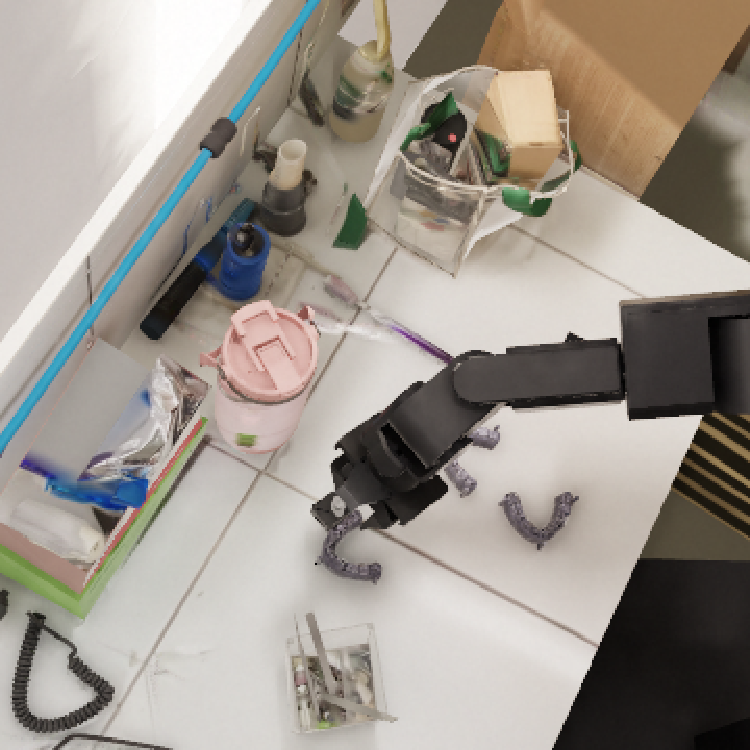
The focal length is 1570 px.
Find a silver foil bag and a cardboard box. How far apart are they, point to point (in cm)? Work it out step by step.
Silver foil bag: pixel (128, 440), depth ≈ 142.8 cm
Cardboard box: pixel (526, 126), depth ≈ 158.6 cm
Gap across the image ≈ 47.7 cm
Depth gap = 158.6 - 142.8 = 15.8 cm
Straight-line distance = sqrt(gap across the image^2 + depth gap^2) = sqrt(47.7^2 + 15.8^2) = 50.2 cm
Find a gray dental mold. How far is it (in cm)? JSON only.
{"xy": [332, 542], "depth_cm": 163.3}
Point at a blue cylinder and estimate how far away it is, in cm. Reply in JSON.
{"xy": [248, 273], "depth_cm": 164.9}
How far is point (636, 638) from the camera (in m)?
2.026
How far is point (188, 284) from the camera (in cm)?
168.6
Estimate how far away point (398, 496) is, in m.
1.469
